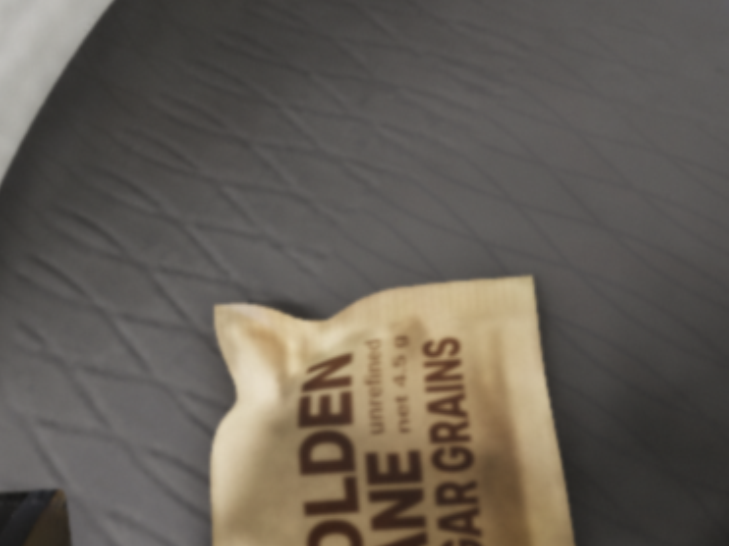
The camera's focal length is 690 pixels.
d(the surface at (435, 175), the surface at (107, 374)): 2.6 inches.
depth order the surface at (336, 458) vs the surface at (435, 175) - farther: The surface at (435, 175).
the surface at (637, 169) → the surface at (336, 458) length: 3.0 inches.
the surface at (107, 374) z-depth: 4.1 inches.
